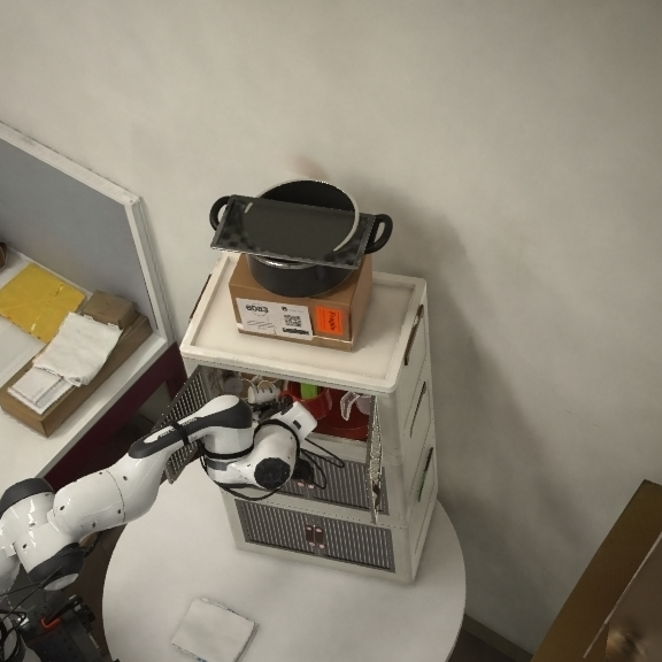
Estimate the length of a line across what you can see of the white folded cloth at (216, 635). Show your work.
Real size: about 17.6 cm
Edge pixels: (184, 619), (246, 650)
Size in pixels = sqrt((246 - 184)^2 + (650 - 619)^2) = 69 px
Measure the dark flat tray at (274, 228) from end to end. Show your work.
Real size: about 29.9 cm
Edge pixels: (220, 221), (366, 242)
Size in pixels = sqrt((366 - 220)^2 + (242 - 221)^2) = 148 px
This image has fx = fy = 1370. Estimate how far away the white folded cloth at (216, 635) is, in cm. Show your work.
Depth = focal length * real size / size in pixels = 1370 * 17.6 / 69 = 349.4 cm
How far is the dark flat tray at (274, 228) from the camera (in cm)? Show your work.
Depth = focal length * real size / size in pixels = 1370 * 29.9 / 148 = 276.8 cm
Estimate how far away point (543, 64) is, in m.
2.314
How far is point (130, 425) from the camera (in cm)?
472.2
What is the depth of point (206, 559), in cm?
349.2
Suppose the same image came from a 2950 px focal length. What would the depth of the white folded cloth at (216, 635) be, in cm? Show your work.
Depth = focal length * real size / size in pixels = 2950 * 17.6 / 69 = 752.5 cm
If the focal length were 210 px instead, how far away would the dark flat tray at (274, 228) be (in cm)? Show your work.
Depth = focal length * real size / size in pixels = 210 * 29.9 / 148 = 42.4 cm
